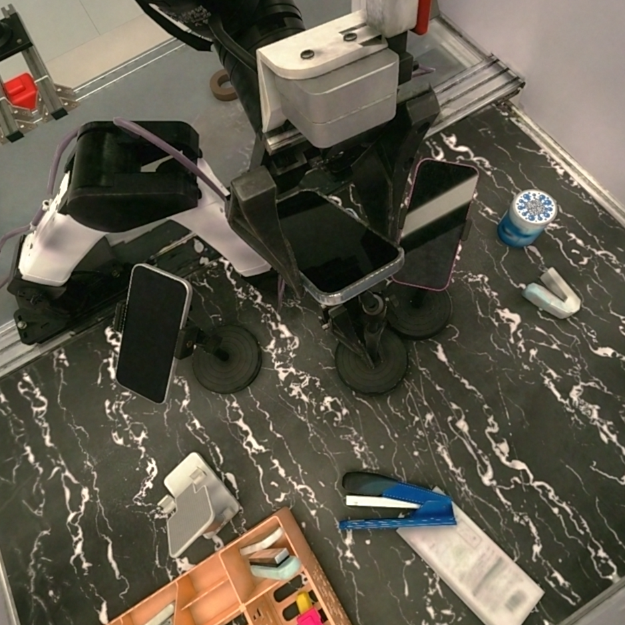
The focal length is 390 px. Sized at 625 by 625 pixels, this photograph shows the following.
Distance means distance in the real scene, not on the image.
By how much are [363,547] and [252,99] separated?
54.5 centimetres

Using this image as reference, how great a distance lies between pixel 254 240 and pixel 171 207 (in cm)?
13.6

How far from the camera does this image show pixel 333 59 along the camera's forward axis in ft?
0.50

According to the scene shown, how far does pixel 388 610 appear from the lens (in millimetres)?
500

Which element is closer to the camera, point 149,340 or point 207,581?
point 149,340

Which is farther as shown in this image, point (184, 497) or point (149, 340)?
point (184, 497)

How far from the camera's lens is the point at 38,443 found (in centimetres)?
61.1

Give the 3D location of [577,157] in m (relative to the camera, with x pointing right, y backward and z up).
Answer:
(0.508, -0.763, 0.296)

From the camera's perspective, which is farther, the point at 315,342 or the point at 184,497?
the point at 315,342

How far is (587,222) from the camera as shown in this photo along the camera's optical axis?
2.182 feet

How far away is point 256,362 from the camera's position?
608 mm

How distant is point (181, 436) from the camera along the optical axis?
23.49 inches

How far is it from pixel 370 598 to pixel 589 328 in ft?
1.66

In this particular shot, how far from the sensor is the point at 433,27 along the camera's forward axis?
0.85 metres

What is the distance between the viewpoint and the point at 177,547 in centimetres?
43.6

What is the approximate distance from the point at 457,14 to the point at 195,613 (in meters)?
1.16

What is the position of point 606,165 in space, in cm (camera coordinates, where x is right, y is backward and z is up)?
(53.1, -71.7, 26.4)
